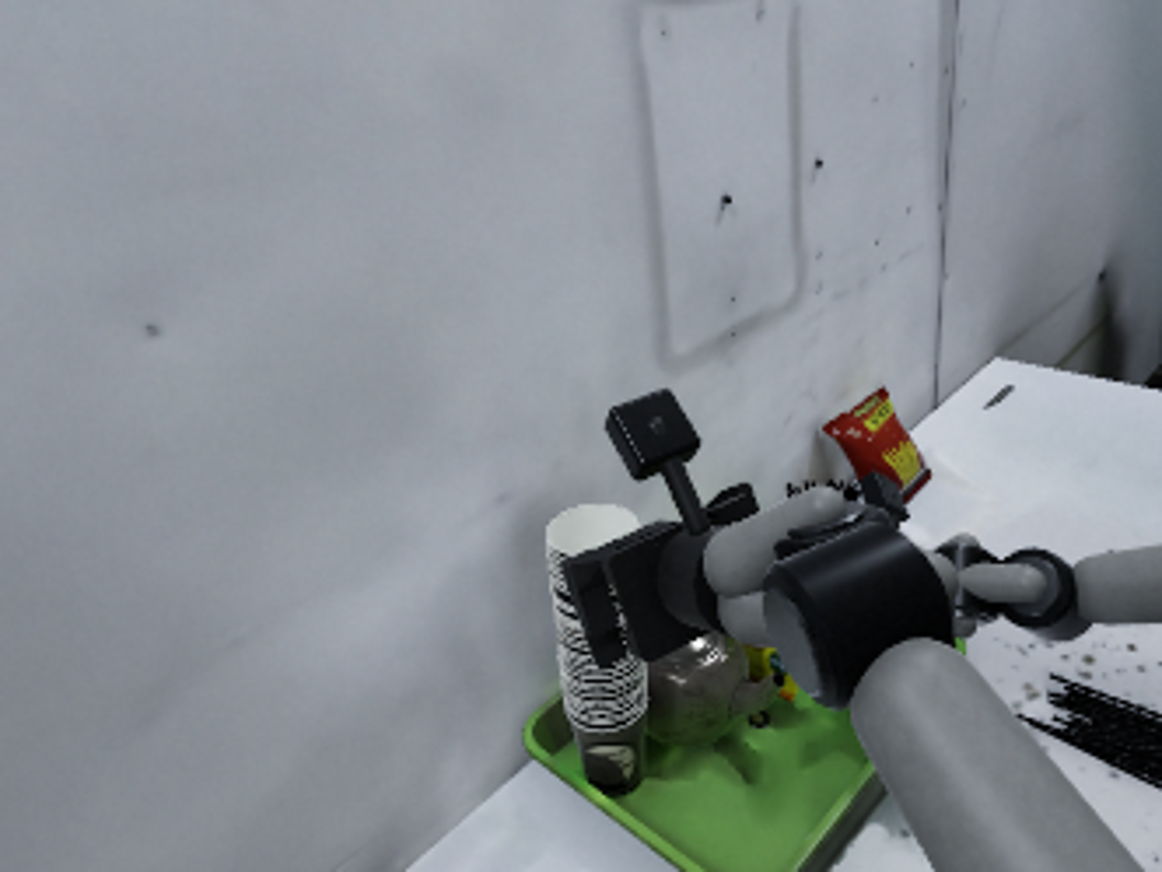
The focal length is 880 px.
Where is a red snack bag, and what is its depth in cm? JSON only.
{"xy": [890, 446], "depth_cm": 110.9}
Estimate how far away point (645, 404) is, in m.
0.505
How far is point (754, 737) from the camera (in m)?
0.816
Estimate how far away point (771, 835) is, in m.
0.723
